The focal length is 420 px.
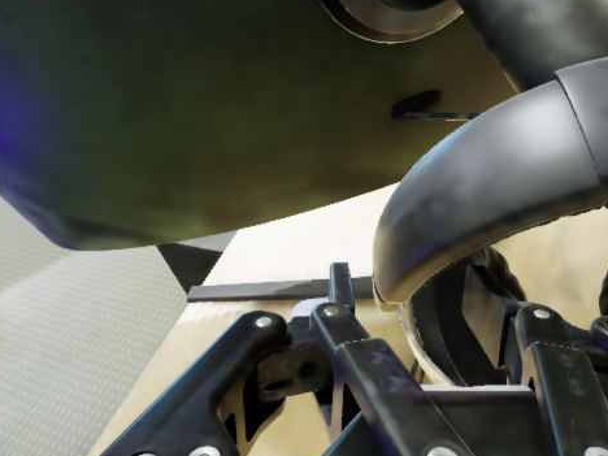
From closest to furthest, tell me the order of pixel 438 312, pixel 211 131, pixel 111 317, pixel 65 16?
1. pixel 438 312
2. pixel 65 16
3. pixel 211 131
4. pixel 111 317

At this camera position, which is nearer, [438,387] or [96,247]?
[438,387]

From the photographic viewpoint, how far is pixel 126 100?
278 mm

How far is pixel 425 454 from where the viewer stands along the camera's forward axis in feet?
0.217

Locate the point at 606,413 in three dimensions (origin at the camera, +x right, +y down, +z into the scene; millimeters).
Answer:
(56, 34, 74)

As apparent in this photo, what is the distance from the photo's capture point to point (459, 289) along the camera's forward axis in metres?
0.212

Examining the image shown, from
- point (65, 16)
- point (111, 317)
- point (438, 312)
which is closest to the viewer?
point (438, 312)

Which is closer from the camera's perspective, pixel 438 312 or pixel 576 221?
pixel 438 312

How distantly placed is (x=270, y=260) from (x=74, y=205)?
227 mm

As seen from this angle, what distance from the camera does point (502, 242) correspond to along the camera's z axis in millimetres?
466

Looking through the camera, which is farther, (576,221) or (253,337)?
(576,221)

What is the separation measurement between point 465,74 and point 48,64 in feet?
0.907

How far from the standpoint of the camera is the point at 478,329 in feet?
0.478

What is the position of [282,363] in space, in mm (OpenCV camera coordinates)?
(-5, 35, 113)

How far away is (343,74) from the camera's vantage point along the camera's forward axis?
0.279 m

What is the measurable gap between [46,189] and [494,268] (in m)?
0.343

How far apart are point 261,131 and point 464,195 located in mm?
202

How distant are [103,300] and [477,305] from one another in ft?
5.589

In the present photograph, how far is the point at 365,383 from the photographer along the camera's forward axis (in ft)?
0.272

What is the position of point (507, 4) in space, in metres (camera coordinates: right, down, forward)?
(0.079, -0.086, 0.154)

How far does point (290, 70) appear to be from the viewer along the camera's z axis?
0.887 feet

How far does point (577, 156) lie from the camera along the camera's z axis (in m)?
0.109

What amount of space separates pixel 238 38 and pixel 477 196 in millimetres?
185
